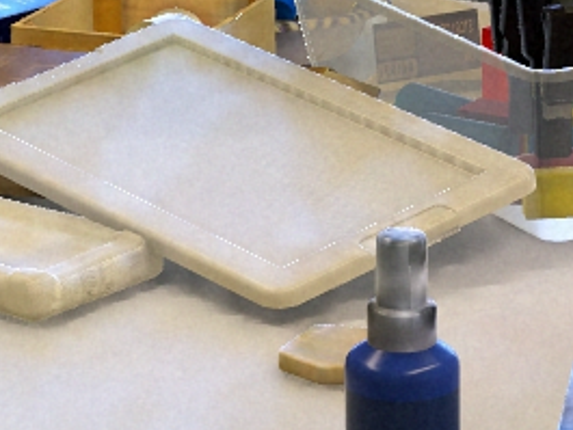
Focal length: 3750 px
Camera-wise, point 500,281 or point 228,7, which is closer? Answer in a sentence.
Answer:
The nearer one is point 500,281.
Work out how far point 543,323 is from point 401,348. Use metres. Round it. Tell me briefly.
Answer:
Close to 0.5 m.
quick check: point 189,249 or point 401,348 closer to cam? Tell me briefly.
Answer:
Point 401,348, I think.
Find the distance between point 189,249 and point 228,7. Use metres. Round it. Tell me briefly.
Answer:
Roughly 0.4 m in a straight line.
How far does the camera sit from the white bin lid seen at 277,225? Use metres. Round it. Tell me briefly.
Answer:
2.1 m.
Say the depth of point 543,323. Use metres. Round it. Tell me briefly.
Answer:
2.1 m from the camera.
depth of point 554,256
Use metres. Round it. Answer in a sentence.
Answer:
Its depth is about 2.2 m.
